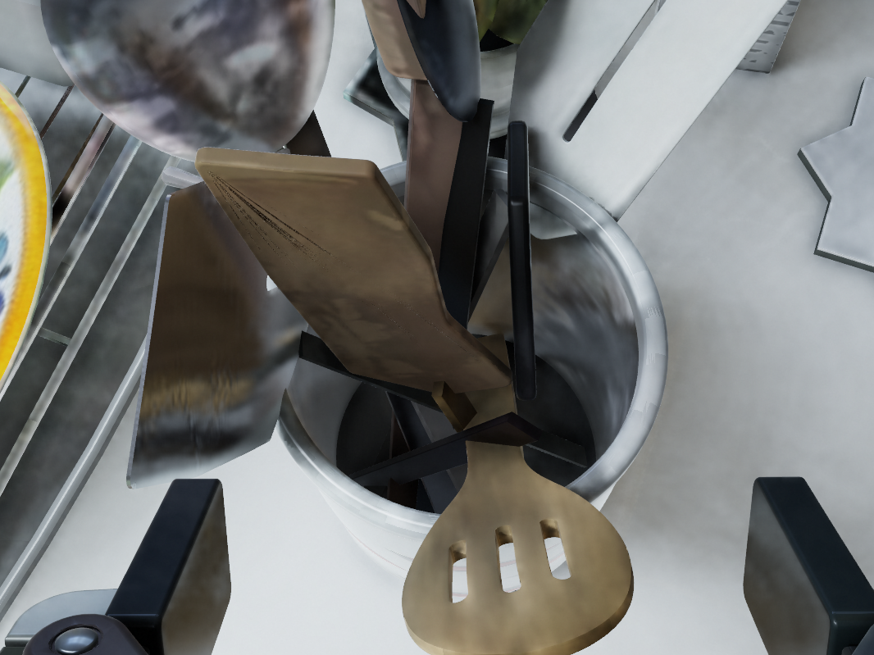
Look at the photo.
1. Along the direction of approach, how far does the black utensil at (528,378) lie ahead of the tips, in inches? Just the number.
7.4
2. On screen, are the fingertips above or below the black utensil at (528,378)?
below
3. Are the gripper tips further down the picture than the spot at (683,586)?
no
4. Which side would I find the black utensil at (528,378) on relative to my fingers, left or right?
right
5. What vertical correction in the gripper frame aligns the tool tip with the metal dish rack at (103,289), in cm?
down 8.2
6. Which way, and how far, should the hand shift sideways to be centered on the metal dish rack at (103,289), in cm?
left 17.5
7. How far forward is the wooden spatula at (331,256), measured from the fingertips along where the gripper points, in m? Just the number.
0.140
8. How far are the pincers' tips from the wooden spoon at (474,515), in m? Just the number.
0.155
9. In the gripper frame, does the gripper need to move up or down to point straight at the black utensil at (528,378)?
down
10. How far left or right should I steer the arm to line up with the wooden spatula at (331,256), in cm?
left 3.9
